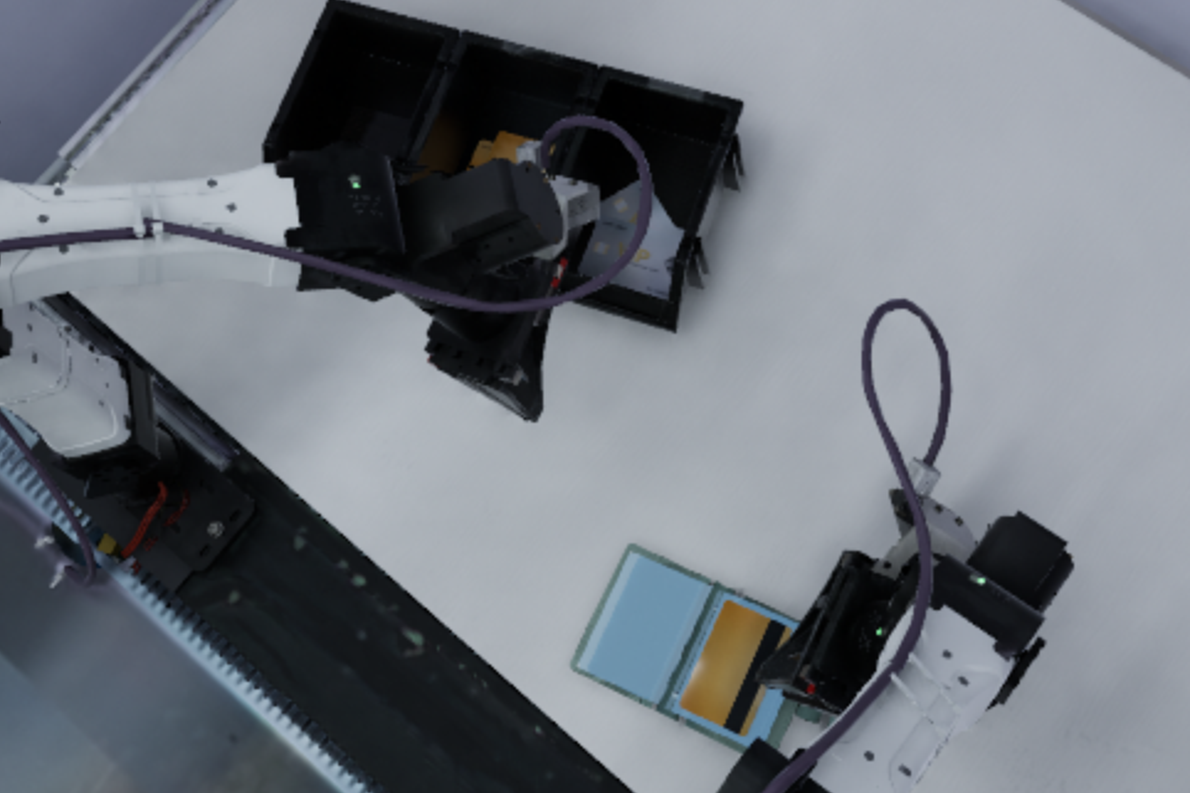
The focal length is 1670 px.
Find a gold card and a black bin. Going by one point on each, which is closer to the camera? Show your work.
Gold card: pixel (729, 695), depth ≈ 120.9 cm
Black bin: pixel (687, 122), depth ≈ 134.9 cm
Comparison: 120.9 < 134.9
Closer to the camera: gold card
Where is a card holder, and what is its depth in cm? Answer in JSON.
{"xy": [655, 616], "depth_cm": 124.5}
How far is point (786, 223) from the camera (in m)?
1.342
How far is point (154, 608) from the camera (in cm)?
130.5
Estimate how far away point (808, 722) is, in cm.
121.0
